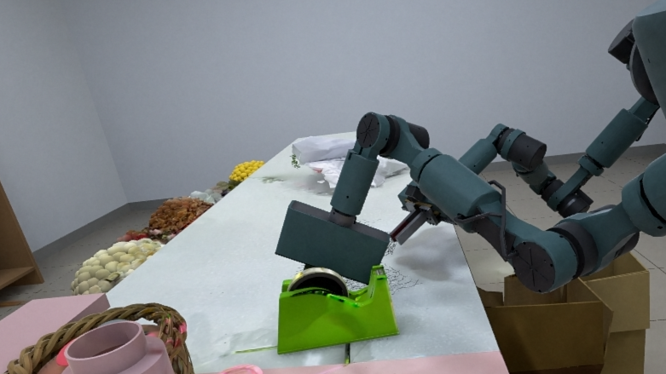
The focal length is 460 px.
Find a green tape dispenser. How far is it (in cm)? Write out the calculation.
Location: (321, 325)
Endpoints: (278, 318), (391, 299)
Size in pixels = √((391 − 278)² + (318 − 299)²) = 115 px
Real size ≈ 15.2 cm
Depth = focal length × real size / size in pixels = 460 × 15.2 / 115 = 60.8 cm
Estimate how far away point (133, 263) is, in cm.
115.6
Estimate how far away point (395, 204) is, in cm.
122.7
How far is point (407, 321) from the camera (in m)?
0.662
